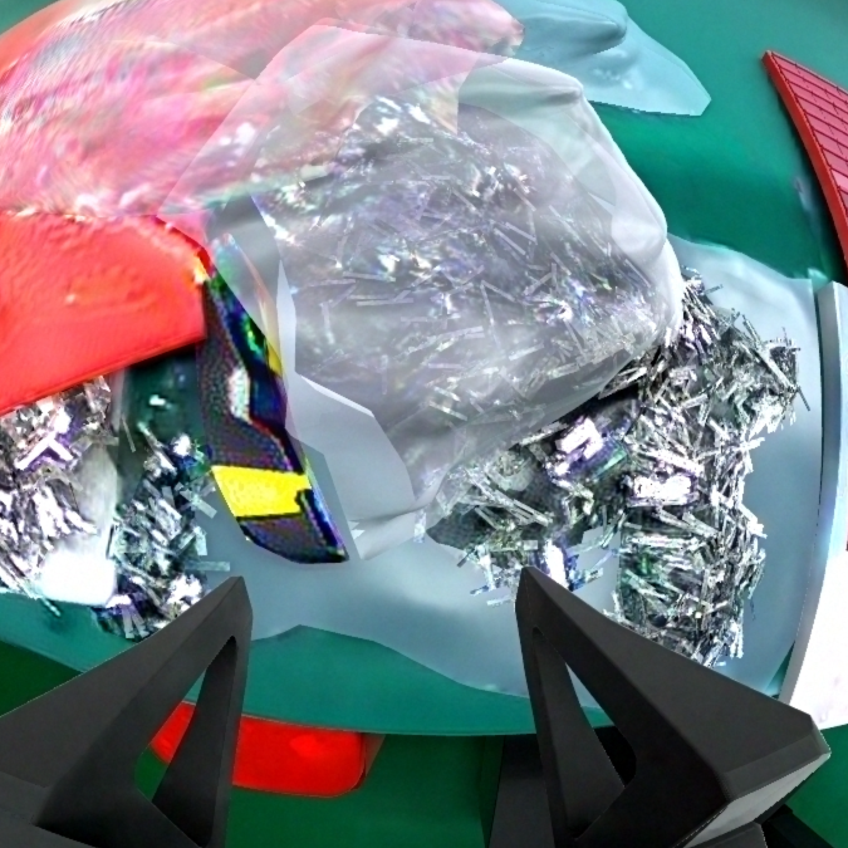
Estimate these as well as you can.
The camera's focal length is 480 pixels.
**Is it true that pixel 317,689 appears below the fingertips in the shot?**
Yes

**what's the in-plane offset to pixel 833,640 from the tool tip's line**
29.7 centimeters to the right, 11.9 centimeters down

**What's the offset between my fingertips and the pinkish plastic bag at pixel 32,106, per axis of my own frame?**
22.9 centimeters to the left, 18.7 centimeters up, 20.2 centimeters forward

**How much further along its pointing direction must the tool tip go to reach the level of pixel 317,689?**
Roughly 7.2 centimeters

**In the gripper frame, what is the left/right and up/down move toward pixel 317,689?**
3.3 centimeters to the left, 14.8 centimeters down

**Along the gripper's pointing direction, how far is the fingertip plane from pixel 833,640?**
Roughly 3.3 centimeters

